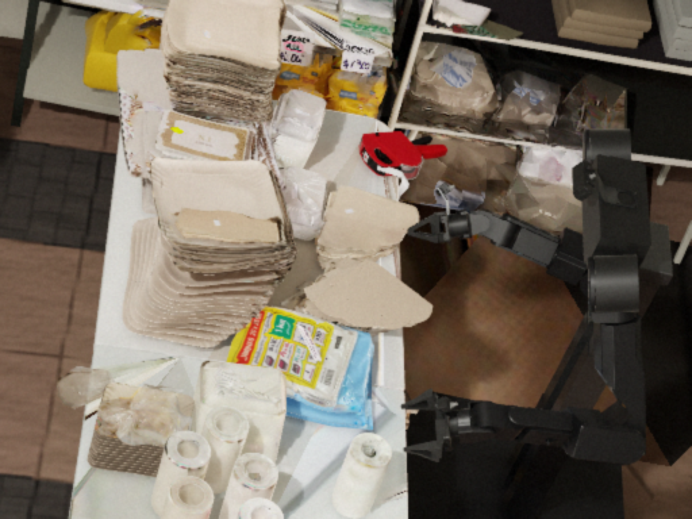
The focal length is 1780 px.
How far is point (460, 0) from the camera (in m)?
5.086
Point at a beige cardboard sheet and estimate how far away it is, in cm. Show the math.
Position in the image: (381, 296)
Opposite edges: (336, 277), (401, 326)
Size in the image = √((401 − 336)² + (326 − 277)²) = 81 px
True size ≈ 20.1 cm
Depth = focal length × true size ÷ size in the image = 1780 × 20.1 ÷ 81 = 441.7 cm
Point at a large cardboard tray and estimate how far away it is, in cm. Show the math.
Position in the image: (242, 189)
Opposite edges: (154, 202), (279, 205)
Size in the image = √((279 − 154)² + (205 − 202)²) = 125 px
True size ≈ 28.8 cm
Depth = focal length × true size ÷ size in the image = 1780 × 28.8 ÷ 125 = 410.1 cm
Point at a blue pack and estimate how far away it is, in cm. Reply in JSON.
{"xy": [349, 388], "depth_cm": 404.2}
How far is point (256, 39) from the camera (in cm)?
438.4
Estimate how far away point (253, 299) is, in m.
4.000
